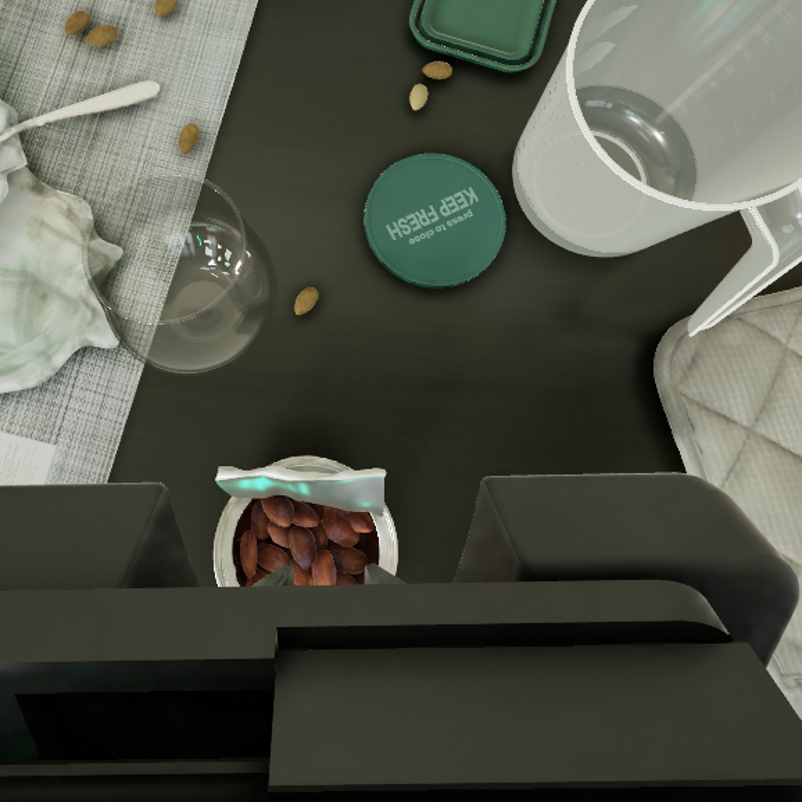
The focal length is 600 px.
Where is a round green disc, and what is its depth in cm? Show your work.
Pixel: (443, 247)
Endpoints: (384, 170), (484, 270)
Apparent span = √((484 − 384)² + (270 − 170)²) = 141 px
Physical span ≈ 8.8 cm
Depth = focal length × physical span ÷ apparent span = 600 × 8.8 ÷ 141 = 37.4 cm
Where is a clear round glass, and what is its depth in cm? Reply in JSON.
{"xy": [151, 258], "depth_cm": 34.9}
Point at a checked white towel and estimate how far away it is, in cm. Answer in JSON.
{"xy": [2, 303], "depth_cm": 35.7}
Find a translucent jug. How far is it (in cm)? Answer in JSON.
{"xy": [724, 36], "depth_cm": 31.9}
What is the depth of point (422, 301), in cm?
37.0
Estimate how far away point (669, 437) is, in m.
0.357
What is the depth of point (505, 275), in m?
0.375
